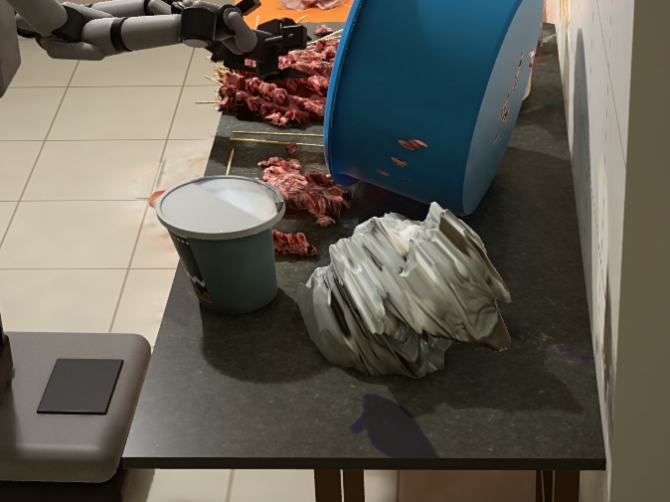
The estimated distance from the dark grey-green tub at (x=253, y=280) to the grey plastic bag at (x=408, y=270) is 0.3 metres.
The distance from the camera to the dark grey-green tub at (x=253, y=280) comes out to 3.0 metres.
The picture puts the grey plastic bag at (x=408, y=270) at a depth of 2.8 metres.
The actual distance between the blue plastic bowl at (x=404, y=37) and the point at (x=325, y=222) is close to 0.4 metres.
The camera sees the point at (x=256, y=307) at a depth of 3.0 metres.
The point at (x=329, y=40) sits 3.9 metres from the camera.
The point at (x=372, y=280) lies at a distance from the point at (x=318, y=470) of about 0.3 metres.
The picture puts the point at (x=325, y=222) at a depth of 3.2 metres.
